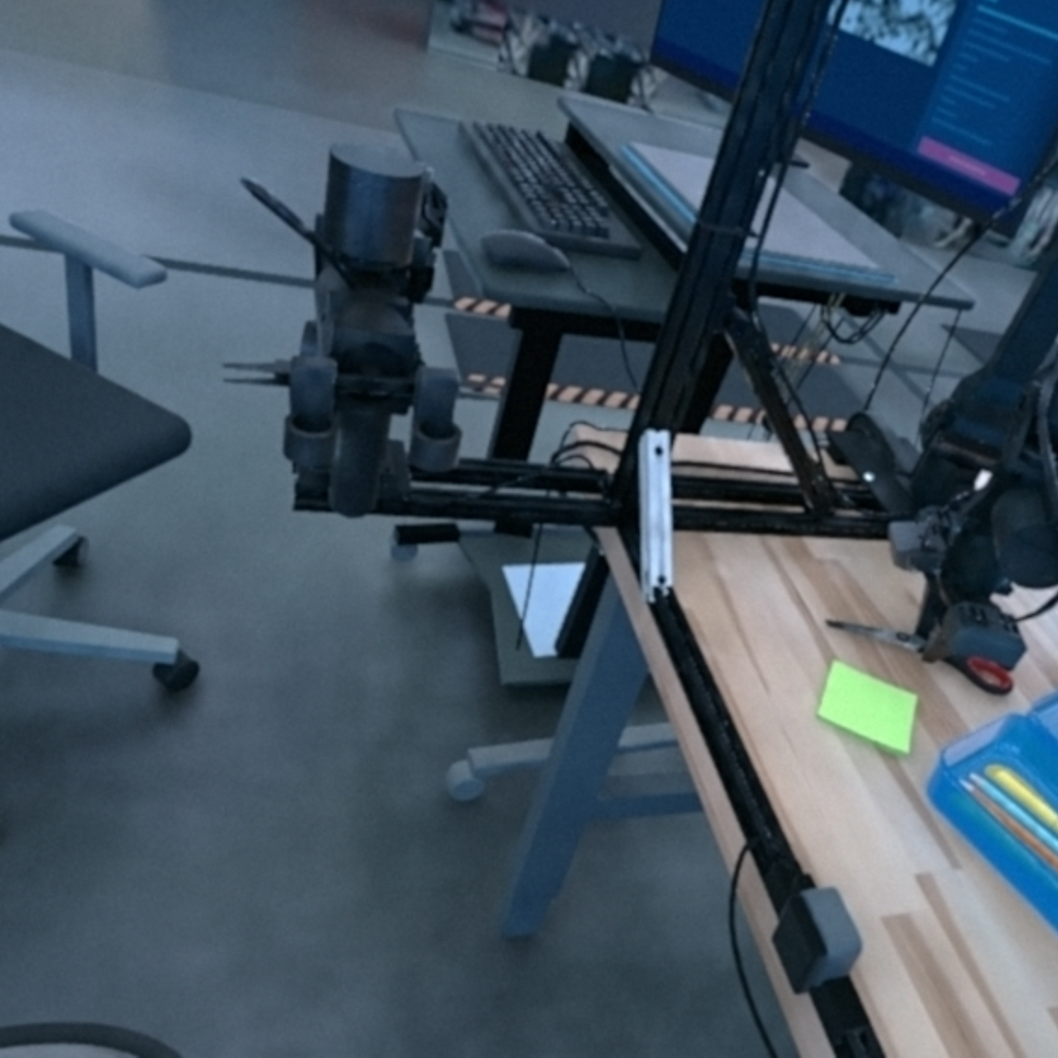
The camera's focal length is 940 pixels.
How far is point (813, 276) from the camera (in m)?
1.232
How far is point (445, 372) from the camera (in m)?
0.556
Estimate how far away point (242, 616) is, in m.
1.755
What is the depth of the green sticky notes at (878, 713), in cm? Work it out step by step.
Physical size: about 7.6 cm
Endpoints: (823, 689), (910, 727)
Size in pixels = sqrt((910 - 823)^2 + (727 - 689)^2) = 95 px
Distance from the camera = focal length * physical size / size in pixels = 940 * 7.6 / 95 = 75.2 cm
